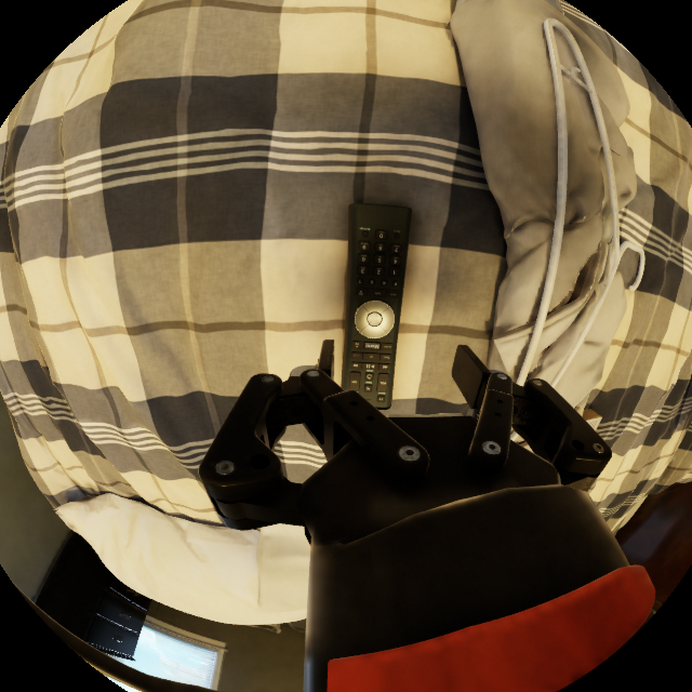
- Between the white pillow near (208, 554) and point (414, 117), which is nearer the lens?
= point (414, 117)
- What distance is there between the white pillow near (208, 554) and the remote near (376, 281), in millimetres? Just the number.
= 501
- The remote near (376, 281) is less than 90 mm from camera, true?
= no
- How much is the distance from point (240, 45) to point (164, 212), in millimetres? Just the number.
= 165
